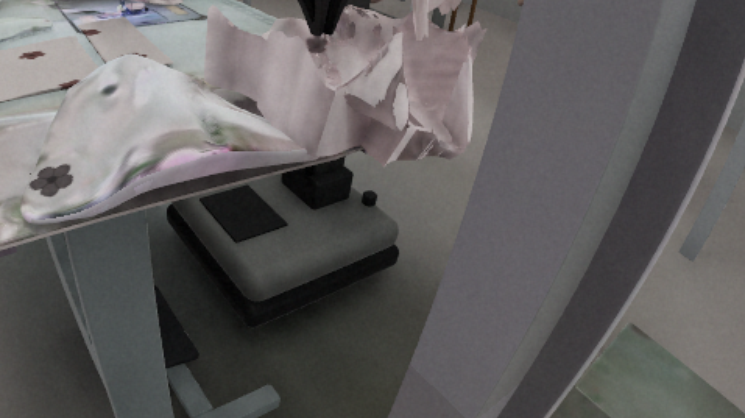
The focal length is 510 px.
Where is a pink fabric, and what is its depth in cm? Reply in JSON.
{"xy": [356, 99], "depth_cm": 31.5}
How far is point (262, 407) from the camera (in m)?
1.000
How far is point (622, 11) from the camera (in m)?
0.111
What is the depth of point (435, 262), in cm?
151.3
